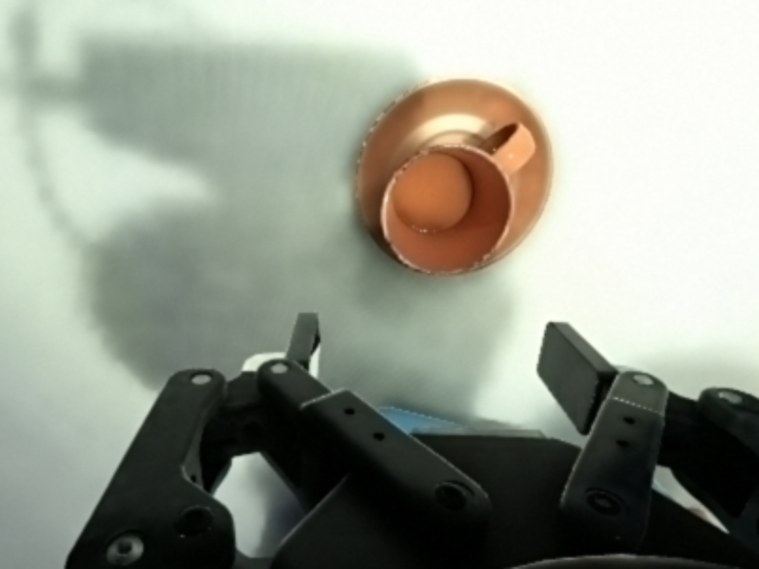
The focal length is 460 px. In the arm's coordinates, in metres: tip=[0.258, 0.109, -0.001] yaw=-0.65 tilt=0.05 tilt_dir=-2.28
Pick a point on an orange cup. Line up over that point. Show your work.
Orange cup: at (471, 217)
Spot straight below the gripper: (404, 252)
Error right in the picture ≈ 0.032 m
Error up in the picture ≈ 0.023 m
Picture right, in the arm's axes = (cos(yaw), sin(yaw)) = (cos(-0.65), sin(-0.65)) = (0.796, -0.605)
Picture up, in the arm's axes = (-sin(yaw), cos(yaw)) = (0.605, 0.796)
Move = error right × picture right + error up × picture up = 0.032 × (0.796, -0.605) + 0.023 × (0.605, 0.796) = (0.039, -0.001) m
Target = tip + move = (0.258, 0.109) + (0.039, -0.001) = (0.297, 0.108) m
Length of the move = √(0.039² + (-0.001)²) = 0.039 m
Lined up before moving (within 0.02 m)? 0.039 ≥ 0.02, so no
